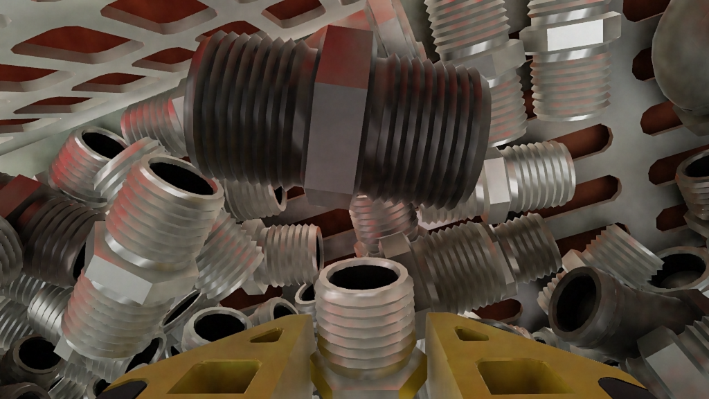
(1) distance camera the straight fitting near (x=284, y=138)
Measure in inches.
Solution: 2.6 in.
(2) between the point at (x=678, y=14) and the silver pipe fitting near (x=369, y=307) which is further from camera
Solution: The point at (x=678, y=14).
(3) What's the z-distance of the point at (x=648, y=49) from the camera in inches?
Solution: 5.3 in.
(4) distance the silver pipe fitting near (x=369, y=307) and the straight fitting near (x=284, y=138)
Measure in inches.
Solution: 1.3 in.
